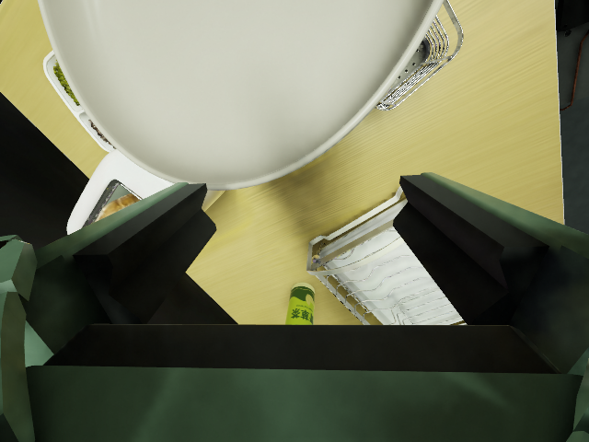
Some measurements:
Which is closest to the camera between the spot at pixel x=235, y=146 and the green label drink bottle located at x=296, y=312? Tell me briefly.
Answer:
the spot at pixel x=235, y=146
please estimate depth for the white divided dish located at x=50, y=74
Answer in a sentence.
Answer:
The camera is 36.5 cm from the white divided dish located at x=50, y=74.
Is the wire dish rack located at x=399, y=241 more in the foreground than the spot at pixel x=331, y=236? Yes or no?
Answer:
Yes.
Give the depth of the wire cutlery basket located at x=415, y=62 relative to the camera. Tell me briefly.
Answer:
Approximately 31.1 cm.
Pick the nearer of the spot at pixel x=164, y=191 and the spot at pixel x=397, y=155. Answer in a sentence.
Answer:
The spot at pixel x=164, y=191 is nearer.
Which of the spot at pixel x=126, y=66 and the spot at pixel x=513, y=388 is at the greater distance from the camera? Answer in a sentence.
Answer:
The spot at pixel x=126, y=66 is the more distant one.
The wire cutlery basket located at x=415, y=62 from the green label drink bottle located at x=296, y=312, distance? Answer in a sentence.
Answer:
It's about 48.6 cm.
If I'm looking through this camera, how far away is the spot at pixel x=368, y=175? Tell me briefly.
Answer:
41.2 cm from the camera.
